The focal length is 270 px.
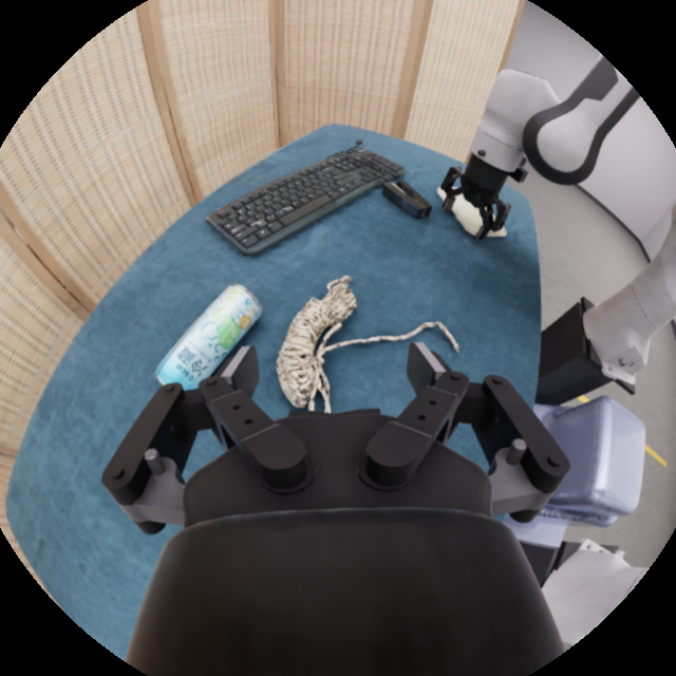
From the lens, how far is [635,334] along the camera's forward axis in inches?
10.55

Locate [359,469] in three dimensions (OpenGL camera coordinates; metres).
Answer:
(0.005, -0.033, -0.061)

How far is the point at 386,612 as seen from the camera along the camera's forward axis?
0.57 inches

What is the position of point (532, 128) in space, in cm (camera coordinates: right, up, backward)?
(23.1, 24.9, -18.5)

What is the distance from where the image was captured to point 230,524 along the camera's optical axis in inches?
1.01

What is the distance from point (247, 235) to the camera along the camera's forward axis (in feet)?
1.287

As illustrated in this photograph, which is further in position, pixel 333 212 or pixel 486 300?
pixel 333 212

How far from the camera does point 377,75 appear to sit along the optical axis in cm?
59.3

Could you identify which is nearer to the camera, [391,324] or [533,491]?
[533,491]

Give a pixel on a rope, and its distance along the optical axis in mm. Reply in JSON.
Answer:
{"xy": [296, 368], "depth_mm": 277}

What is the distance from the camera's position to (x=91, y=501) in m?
0.202

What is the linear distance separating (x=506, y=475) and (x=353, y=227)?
44.6 cm

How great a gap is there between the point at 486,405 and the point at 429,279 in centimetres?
33.5

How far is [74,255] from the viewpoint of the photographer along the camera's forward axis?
1.315ft

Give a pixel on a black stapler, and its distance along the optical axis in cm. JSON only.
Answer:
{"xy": [409, 198], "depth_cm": 45.6}

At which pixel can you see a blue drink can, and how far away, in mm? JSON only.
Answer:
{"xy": [193, 358], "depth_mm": 259}

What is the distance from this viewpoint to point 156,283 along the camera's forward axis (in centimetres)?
36.3

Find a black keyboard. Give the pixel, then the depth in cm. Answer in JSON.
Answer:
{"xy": [318, 189], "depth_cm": 46.1}

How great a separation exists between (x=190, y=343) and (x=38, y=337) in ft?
1.904

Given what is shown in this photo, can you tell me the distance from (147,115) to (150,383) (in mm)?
676

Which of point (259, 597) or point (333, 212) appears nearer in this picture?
point (259, 597)
